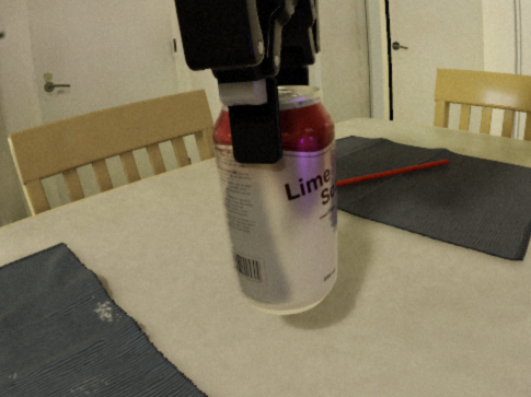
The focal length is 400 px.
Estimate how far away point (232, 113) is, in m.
0.17
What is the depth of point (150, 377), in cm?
23.6
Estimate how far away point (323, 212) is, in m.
0.20
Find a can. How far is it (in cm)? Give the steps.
Location: (301, 213)
Opposite edges: (222, 208), (337, 193)
Size in pixels = sqrt((337 - 222)^2 + (208 - 193)^2) = 116 px
Actual size ≈ 6.0 cm
Depth = focal length * actual size / size in pixels = 400 * 6.0 / 116 = 20.7 cm
